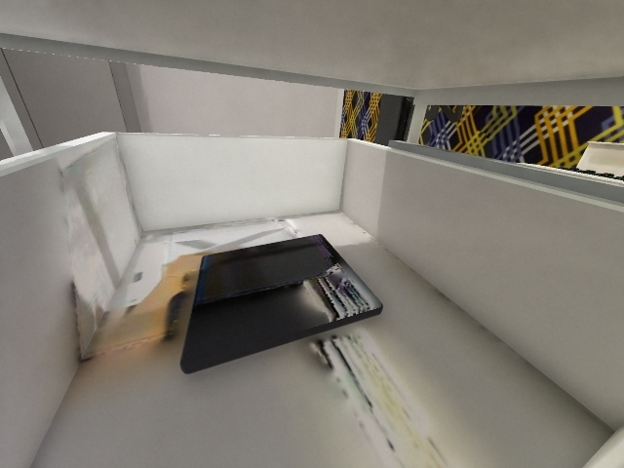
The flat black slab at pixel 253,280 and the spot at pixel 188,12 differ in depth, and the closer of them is the spot at pixel 188,12.
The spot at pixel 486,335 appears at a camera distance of 15.1 cm.
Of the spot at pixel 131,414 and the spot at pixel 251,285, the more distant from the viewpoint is the spot at pixel 251,285.
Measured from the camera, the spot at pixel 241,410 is 10.5 cm away.
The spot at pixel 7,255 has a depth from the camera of 8.6 cm.
